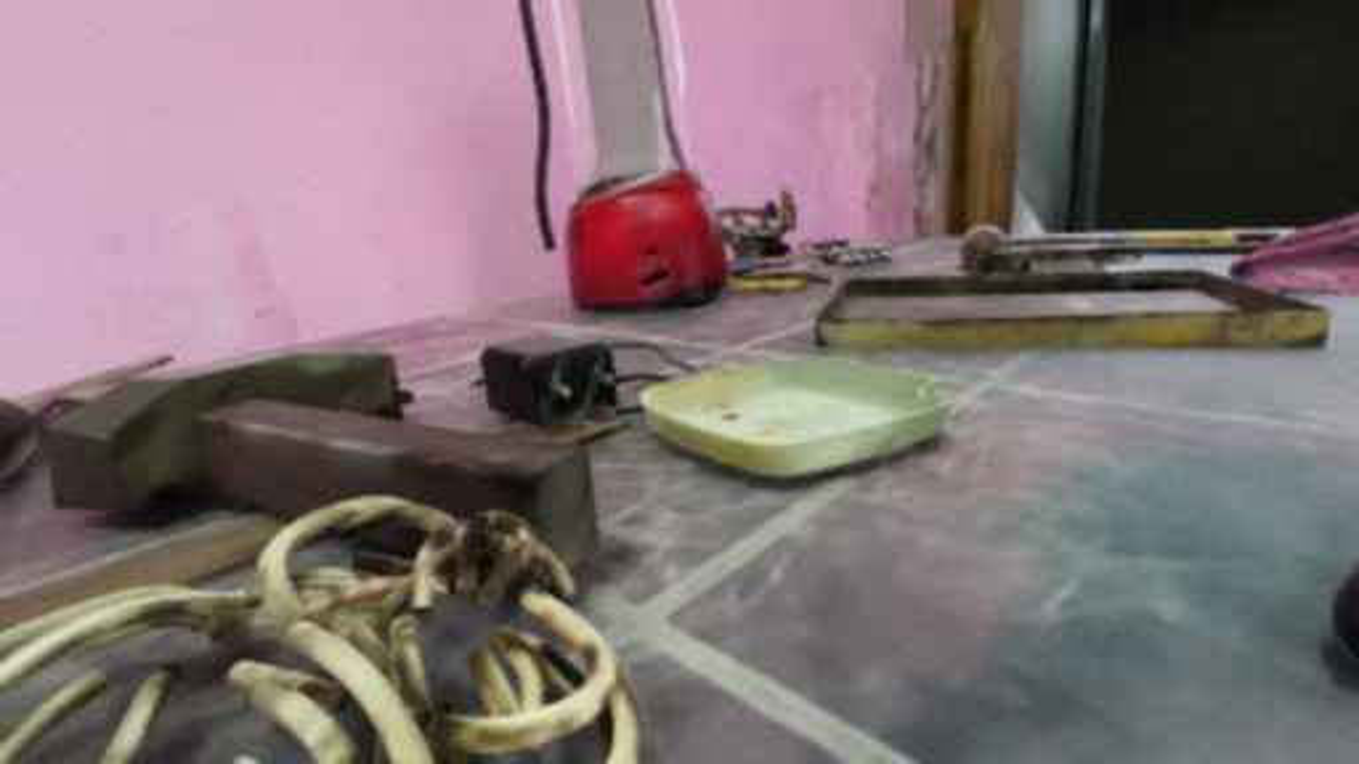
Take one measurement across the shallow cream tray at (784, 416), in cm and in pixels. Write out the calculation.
True span: about 9.6 cm
Edge pixels: (664, 434), (939, 395)
Apparent span = sqrt((939 - 664)^2 + (434 - 395)^2) = 278 px
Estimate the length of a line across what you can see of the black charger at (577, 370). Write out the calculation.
True span: about 3.1 cm
Edge pixels: (572, 339), (586, 413)
Apparent span = sqrt((586 - 572)^2 + (413 - 339)^2) = 75 px
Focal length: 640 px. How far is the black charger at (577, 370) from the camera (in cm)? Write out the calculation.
Depth = focal length * true span / apparent span = 640 * 3.1 / 75 = 26.5 cm
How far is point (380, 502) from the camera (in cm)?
15.2
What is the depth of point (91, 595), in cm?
16.2
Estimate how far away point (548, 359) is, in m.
0.25
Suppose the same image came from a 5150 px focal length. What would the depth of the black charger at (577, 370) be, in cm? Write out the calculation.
Depth = focal length * true span / apparent span = 5150 * 3.1 / 75 = 212.9 cm
